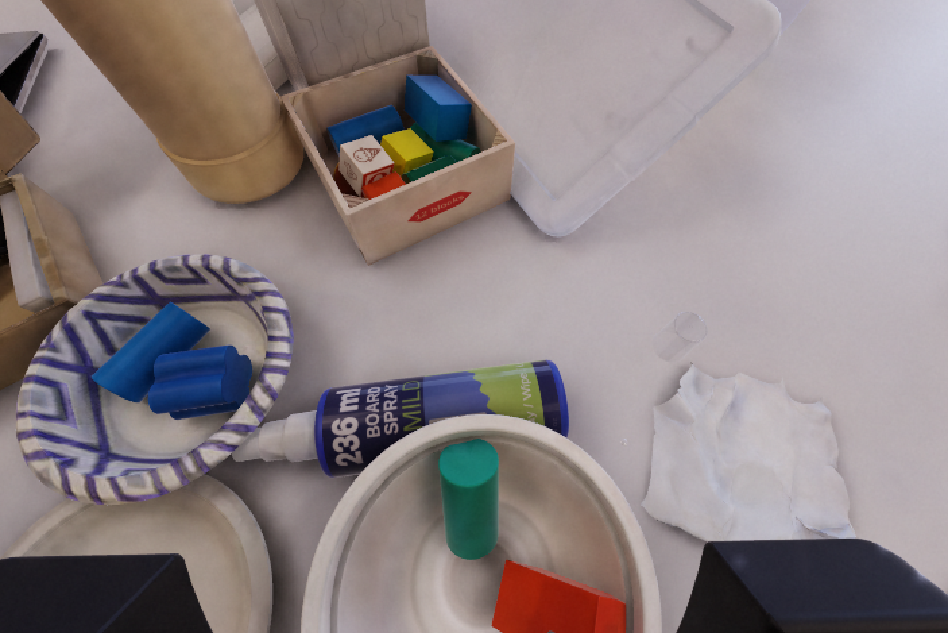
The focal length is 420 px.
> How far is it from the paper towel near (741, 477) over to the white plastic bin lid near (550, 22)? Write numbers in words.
three hundred sixty-six millimetres
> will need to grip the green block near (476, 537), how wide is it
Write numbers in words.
twenty-eight millimetres
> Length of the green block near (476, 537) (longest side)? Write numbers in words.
sixty-three millimetres
